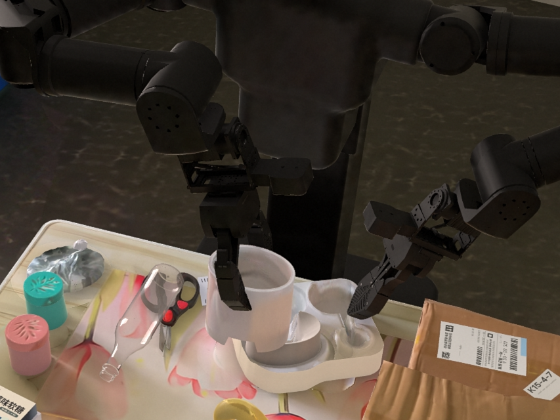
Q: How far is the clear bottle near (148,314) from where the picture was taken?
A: 1.60 meters
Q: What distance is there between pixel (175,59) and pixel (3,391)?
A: 0.55 meters
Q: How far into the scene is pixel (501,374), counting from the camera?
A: 1.42 meters
